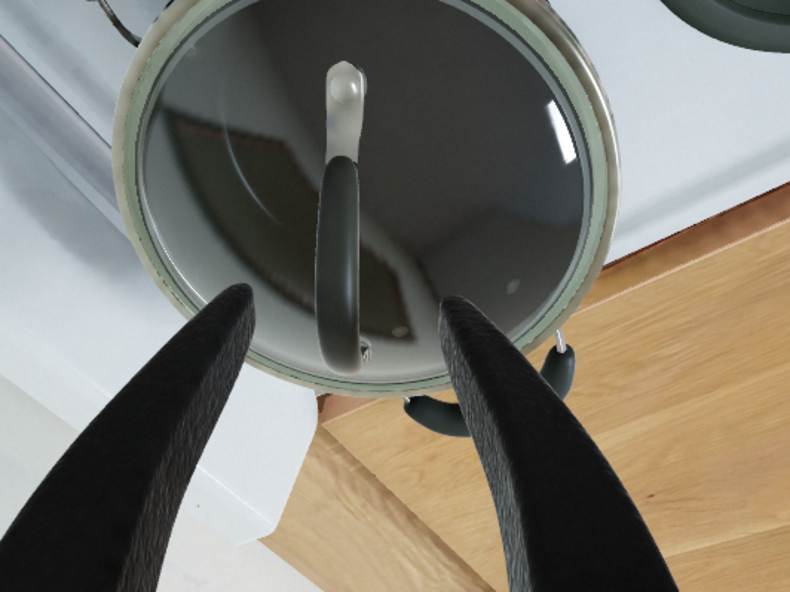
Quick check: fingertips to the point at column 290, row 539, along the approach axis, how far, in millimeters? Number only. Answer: 201
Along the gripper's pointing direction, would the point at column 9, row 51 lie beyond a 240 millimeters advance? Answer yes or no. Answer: No.
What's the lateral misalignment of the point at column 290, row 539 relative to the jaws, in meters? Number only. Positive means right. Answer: -0.069
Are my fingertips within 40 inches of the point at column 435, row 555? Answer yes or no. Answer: Yes.
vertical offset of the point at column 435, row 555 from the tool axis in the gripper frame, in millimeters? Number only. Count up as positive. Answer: -384
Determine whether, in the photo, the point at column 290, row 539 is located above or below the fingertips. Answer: Below.
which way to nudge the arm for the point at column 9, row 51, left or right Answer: left
